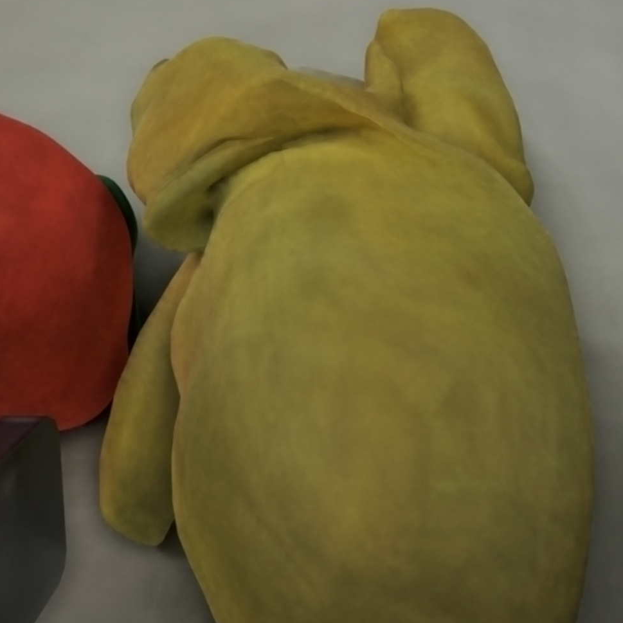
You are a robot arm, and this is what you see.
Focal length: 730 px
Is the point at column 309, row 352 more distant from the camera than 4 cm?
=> yep
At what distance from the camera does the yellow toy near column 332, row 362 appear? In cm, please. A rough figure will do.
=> ~8 cm
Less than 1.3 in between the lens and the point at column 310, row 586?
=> nope
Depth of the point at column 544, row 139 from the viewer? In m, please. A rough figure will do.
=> ~0.17 m
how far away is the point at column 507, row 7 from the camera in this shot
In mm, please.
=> ~199 mm
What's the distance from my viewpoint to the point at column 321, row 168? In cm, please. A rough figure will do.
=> ~10 cm
